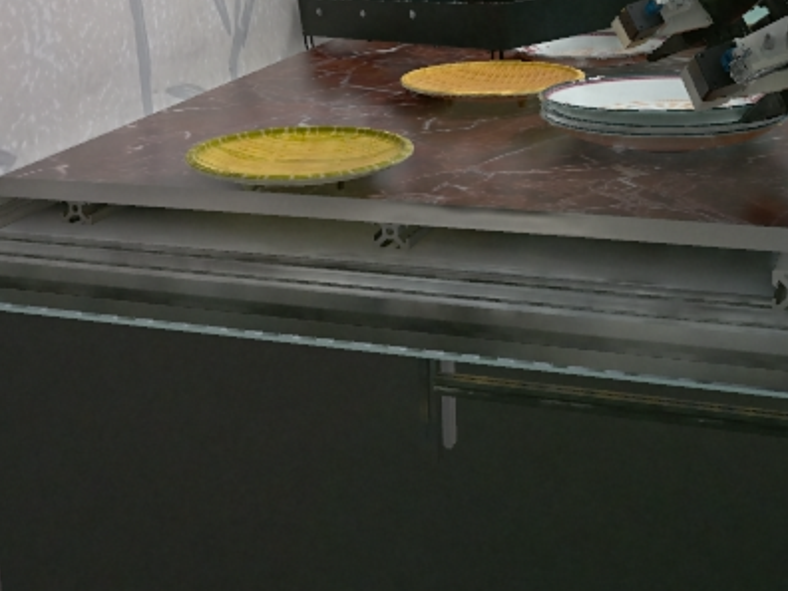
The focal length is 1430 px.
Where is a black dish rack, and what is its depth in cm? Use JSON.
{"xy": [444, 6], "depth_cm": 159.0}
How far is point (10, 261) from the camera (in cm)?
110.9
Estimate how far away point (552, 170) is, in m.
1.12
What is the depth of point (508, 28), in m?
1.52
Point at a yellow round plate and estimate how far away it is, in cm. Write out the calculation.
Pixel: (353, 156)
Edge pixels: (185, 158), (407, 158)
Apparent size = 407 - 185 = 222 px
Actual size ≈ 17.2 cm
Distance = focal length · actual size / apparent size = 1430 · 17.2 / 222 = 110.8 cm
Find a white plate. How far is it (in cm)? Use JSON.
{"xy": [655, 146], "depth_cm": 112.0}
